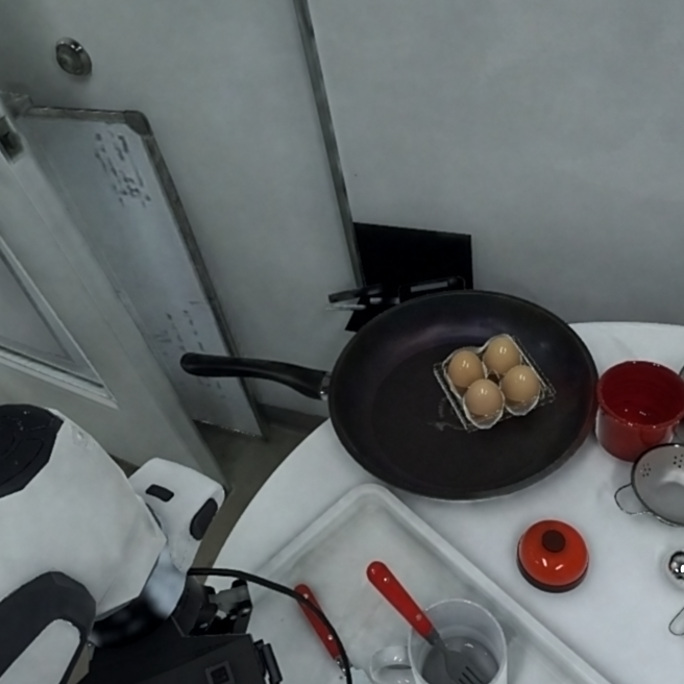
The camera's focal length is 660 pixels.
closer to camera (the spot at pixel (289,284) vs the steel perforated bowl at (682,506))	steel perforated bowl at (682,506)
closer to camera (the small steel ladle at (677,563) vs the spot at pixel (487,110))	small steel ladle at (677,563)
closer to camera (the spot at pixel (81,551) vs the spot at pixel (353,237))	spot at pixel (81,551)
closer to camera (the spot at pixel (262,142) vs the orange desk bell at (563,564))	orange desk bell at (563,564)
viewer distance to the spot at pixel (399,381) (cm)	85.4
